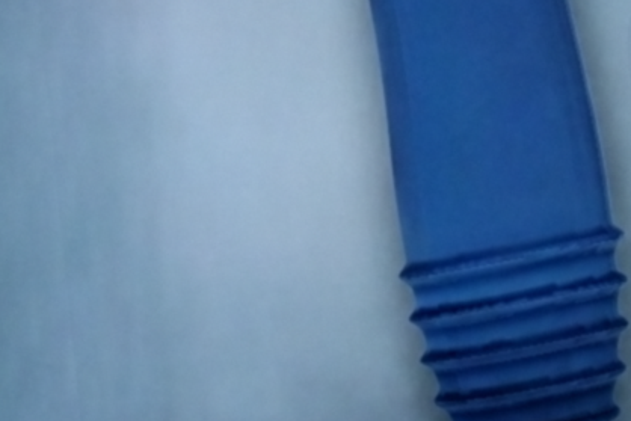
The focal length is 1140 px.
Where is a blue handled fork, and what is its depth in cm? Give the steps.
Pixel: (456, 55)
Opposite edges: (400, 232), (611, 206)
Apparent size = √((611 − 400)² + (232 − 206)²) = 213 px
Physical size ≈ 2.3 cm
Distance from the camera = focal length × physical size / apparent size = 1140 × 2.3 / 213 = 12.3 cm
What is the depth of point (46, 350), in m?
0.131
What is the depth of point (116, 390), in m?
0.138
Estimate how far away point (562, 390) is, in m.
0.124
